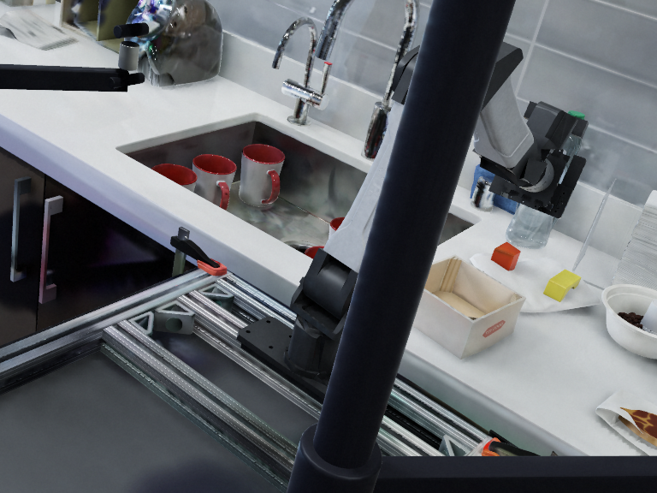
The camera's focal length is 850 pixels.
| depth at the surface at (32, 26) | 2.0 metres |
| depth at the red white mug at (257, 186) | 1.8 metres |
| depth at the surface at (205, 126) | 1.7 metres |
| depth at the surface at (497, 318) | 1.2 metres |
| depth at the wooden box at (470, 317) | 1.1 metres |
